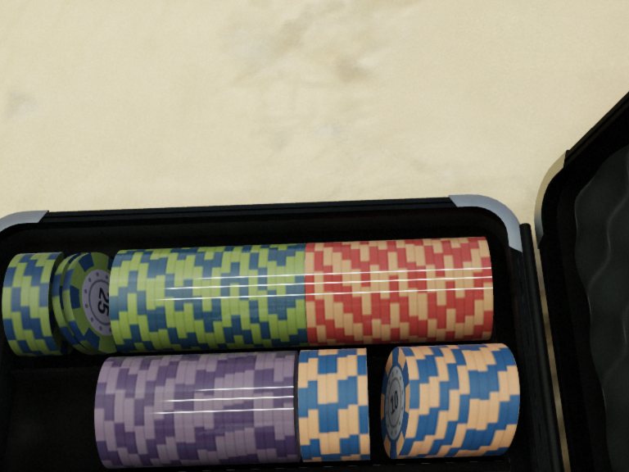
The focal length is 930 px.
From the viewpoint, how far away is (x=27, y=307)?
337 mm

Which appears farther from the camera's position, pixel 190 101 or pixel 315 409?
pixel 190 101

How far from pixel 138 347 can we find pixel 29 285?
0.045m

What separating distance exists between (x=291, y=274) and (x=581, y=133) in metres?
0.158

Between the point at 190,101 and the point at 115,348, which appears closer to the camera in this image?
the point at 115,348

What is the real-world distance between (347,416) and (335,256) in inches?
2.37

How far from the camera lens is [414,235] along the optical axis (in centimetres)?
36.3

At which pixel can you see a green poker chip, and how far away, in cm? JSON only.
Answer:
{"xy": [69, 260], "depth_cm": 34.8}

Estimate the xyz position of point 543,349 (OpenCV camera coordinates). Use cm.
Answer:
(7.9, 3.9, 31.8)

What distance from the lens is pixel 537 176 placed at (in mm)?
398

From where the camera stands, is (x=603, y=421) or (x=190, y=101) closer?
(x=603, y=421)

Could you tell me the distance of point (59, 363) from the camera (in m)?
0.365

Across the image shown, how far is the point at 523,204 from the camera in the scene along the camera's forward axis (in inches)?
15.42

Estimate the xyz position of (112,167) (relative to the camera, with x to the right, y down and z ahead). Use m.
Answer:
(-0.089, -0.030, 0.415)

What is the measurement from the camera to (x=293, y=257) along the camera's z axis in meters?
0.338

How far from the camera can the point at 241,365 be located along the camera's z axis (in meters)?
0.320

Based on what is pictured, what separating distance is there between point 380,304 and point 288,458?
0.062 metres

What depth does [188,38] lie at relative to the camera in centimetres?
44.9
